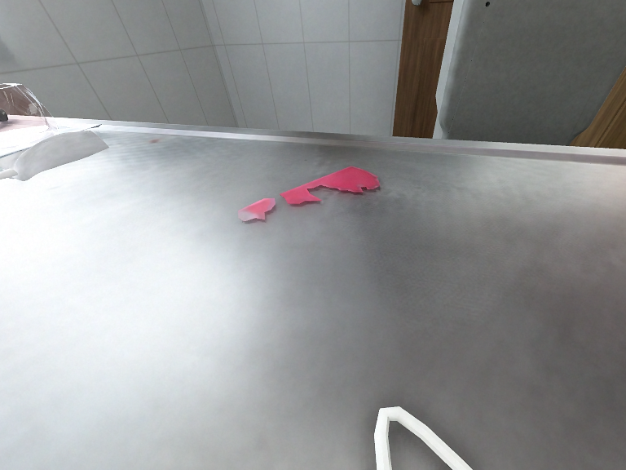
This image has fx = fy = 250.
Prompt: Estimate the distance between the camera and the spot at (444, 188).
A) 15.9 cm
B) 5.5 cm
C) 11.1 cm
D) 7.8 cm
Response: A

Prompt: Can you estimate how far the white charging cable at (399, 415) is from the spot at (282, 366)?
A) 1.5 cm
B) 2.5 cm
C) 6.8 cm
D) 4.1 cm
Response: D

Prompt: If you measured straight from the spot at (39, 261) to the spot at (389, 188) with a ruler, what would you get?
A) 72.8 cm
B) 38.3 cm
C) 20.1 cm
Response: C

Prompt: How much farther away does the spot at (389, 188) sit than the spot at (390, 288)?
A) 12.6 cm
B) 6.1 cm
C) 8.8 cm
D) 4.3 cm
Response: B

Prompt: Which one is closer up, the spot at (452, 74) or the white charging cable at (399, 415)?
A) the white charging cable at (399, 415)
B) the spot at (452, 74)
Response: A

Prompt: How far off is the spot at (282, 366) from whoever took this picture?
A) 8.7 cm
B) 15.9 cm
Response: A

